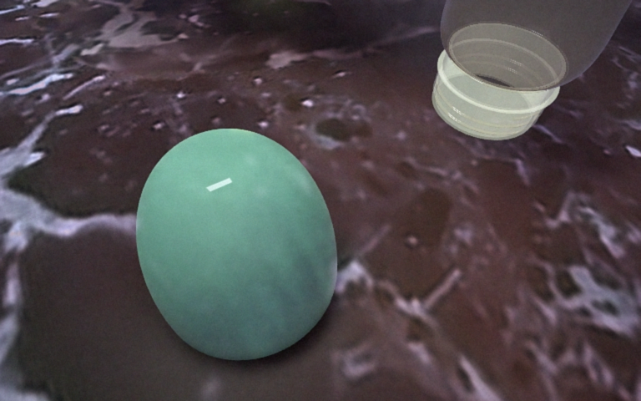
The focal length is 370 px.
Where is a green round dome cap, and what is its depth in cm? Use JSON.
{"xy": [220, 278], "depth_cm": 8.2}
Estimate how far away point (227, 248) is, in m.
0.079
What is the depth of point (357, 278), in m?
0.127
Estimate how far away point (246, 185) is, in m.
0.080
